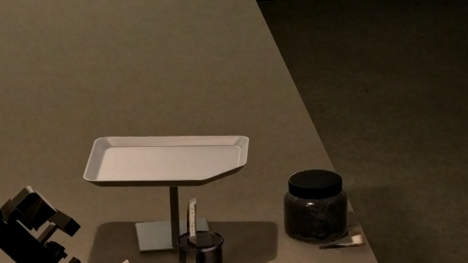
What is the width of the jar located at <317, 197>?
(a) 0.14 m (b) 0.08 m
(a) 0.14 m

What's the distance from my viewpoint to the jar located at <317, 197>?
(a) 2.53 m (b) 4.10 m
(b) 4.10 m

